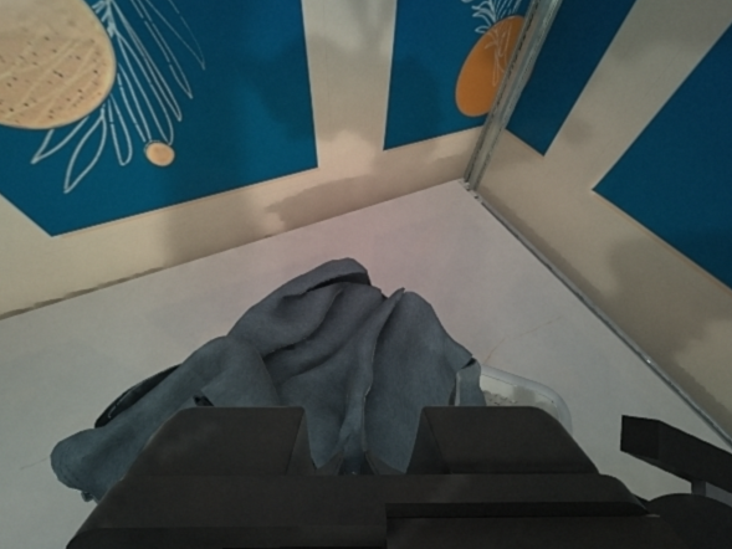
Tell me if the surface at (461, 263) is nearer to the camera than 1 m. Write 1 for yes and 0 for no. 1
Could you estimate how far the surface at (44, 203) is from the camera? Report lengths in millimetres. It's roughly 385 mm from the lens.
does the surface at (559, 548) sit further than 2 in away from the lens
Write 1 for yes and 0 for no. 0
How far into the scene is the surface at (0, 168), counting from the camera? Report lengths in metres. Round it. I'd say 0.34 m.
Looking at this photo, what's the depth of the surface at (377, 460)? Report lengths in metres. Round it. Estimated at 0.11 m.
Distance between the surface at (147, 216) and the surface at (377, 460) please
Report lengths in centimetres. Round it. It's about 52 cm.
